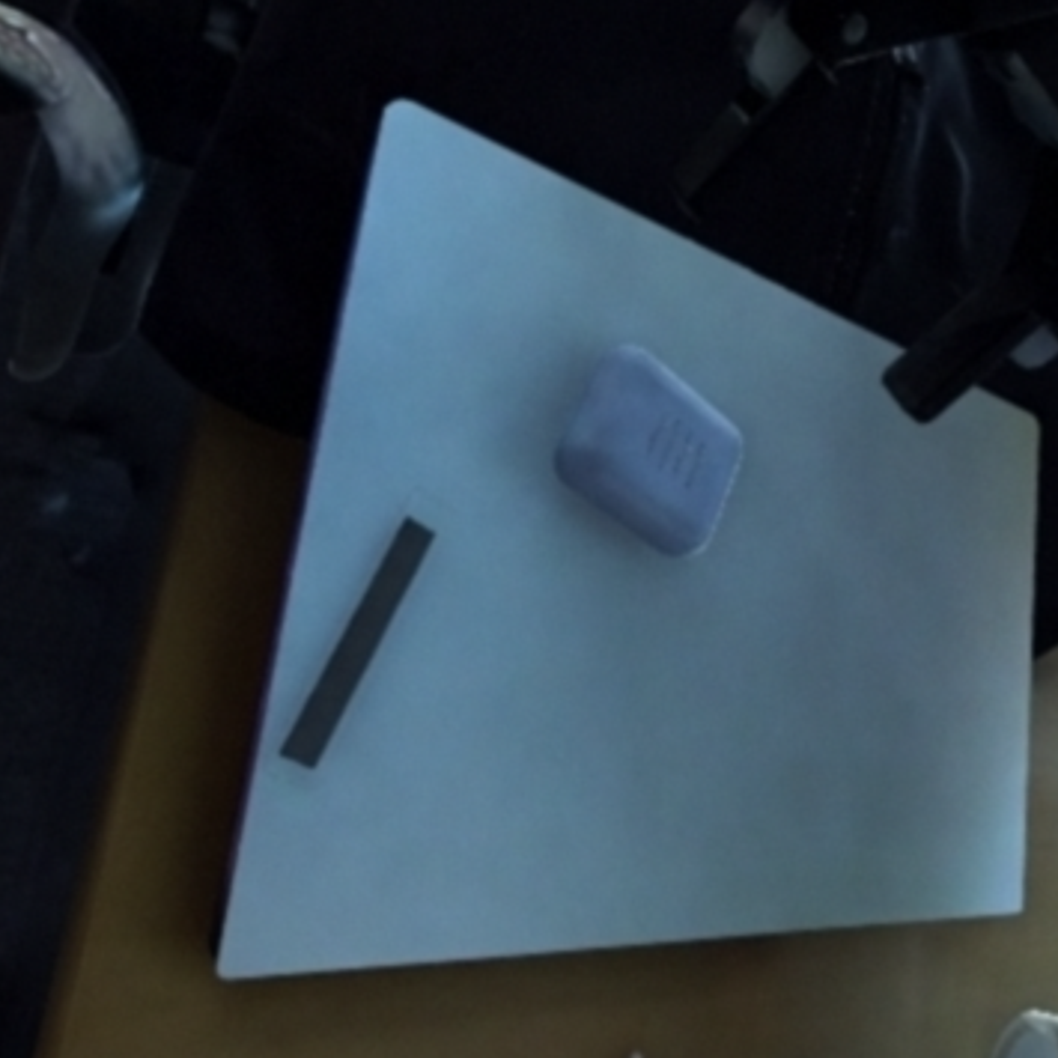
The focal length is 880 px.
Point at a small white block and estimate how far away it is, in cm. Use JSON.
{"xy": [666, 451], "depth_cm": 22.6}
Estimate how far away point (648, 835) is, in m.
0.240
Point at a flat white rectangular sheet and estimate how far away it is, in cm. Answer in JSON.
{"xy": [657, 749], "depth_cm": 24.4}
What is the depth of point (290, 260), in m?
0.205
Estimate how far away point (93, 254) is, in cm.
19.8
